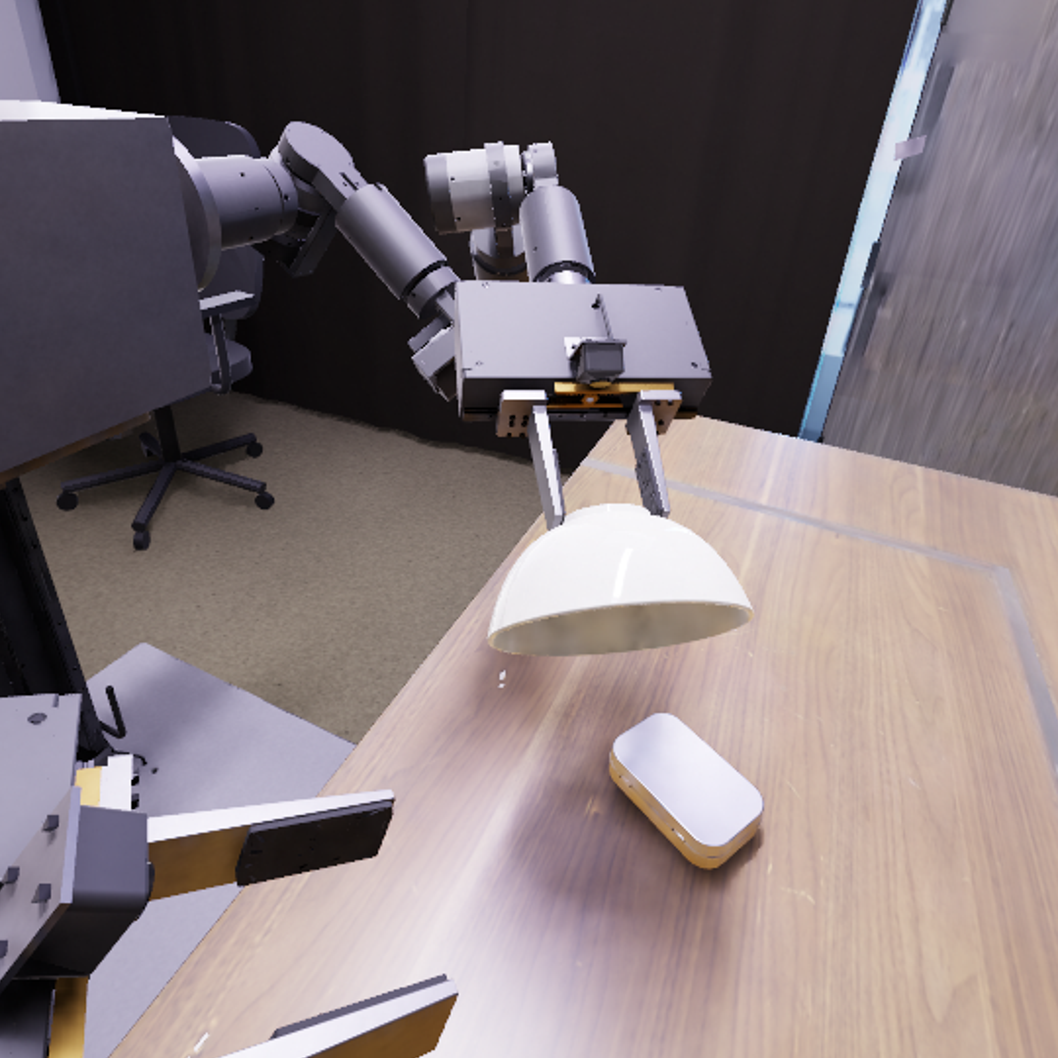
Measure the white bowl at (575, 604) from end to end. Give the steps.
Real size ≈ 11.3 cm
Endpoints: (501, 591), (726, 566)
Size in the image = sqrt((726 - 501)^2 + (591 - 566)^2) = 226 px
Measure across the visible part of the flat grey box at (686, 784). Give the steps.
Real size ≈ 6.3 cm
Endpoints: (651, 820), (717, 754)
Size in the image = sqrt((717 - 651)^2 + (820 - 754)^2) = 93 px
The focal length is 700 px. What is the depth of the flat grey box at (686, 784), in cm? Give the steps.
Depth = focal length * real size / size in the image = 700 * 6.3 / 93 = 47.4 cm
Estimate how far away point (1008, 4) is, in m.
1.647
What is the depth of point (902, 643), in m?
0.617
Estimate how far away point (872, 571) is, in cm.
70.9
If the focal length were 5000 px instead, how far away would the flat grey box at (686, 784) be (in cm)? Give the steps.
Depth = focal length * real size / size in the image = 5000 * 6.3 / 93 = 338.7 cm
